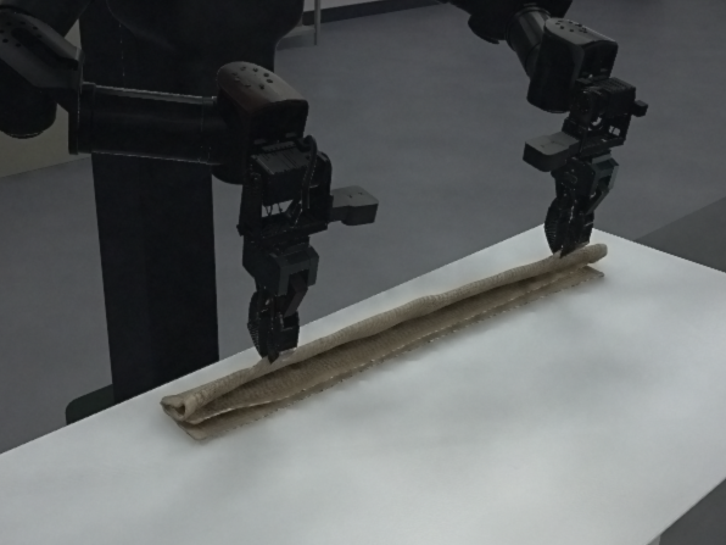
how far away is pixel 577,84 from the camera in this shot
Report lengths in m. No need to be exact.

1.4 meters.

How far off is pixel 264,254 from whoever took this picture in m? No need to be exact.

1.1 meters.

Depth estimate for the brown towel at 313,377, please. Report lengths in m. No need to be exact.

1.3 meters.

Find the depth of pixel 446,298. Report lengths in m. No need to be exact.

1.4 meters.

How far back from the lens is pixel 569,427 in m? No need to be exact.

1.3 meters.

